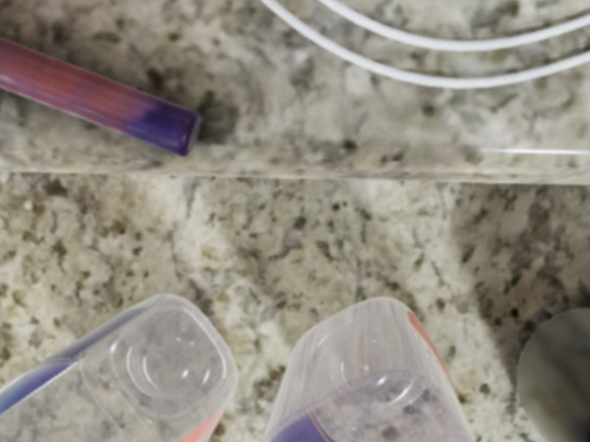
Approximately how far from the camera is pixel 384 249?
1.056 feet

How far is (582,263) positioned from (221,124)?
0.640 feet

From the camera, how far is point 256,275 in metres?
0.329

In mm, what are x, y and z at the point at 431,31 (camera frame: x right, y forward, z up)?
(40, 199, 55)

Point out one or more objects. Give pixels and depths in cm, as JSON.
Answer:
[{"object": "transparent bottle", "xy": [376, 390], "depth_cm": 18.5}]

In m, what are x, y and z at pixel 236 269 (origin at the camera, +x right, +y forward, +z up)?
(-0.027, 0.330, -0.023)

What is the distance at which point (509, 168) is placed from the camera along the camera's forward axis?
20.3 centimetres

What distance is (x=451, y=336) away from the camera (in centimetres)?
32.2

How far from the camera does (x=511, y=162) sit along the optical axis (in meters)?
0.202

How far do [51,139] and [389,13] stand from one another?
10.7 centimetres

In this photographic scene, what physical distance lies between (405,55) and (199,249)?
16.3 centimetres

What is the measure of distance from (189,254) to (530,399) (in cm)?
16.7

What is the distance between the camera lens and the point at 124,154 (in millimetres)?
213

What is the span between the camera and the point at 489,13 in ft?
0.646

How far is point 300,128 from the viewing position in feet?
0.673
